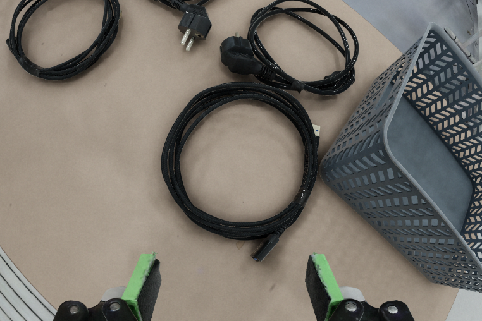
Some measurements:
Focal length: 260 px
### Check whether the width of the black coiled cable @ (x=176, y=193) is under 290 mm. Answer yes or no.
yes

